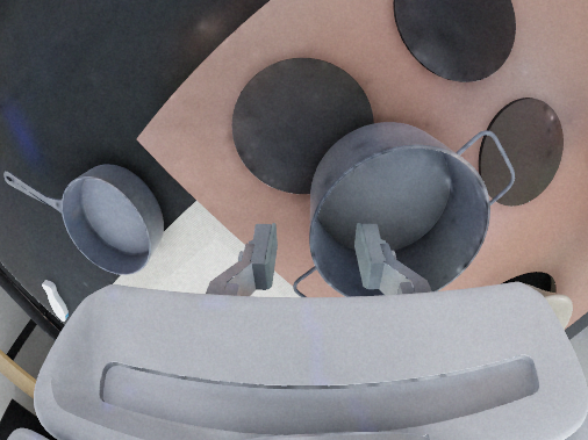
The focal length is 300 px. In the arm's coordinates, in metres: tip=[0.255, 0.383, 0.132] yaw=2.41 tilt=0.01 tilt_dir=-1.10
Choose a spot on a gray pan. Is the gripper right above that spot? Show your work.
Gray pan: at (108, 230)
Where the gripper would land: (314, 195)
Error right in the image ≈ -0.239 m
Error up in the image ≈ -0.068 m
Image right, in the arm's axes = (cos(yaw), sin(yaw)) = (cos(2.41), sin(2.41)) = (-0.744, 0.668)
Image up, in the arm's axes = (-sin(yaw), cos(yaw)) = (-0.668, -0.744)
Move = error right × image right + error up × image up = -0.239 × (-0.744, 0.668) + (-0.068) × (-0.668, -0.744) = (0.223, -0.109) m
Target = tip + move = (0.255, 0.383) + (0.223, -0.109) = (0.478, 0.274) m
Length of the move = √(0.223² + (-0.109)²) = 0.248 m
Lined up (within 0.02 m)? 0.248 ≥ 0.02, so no
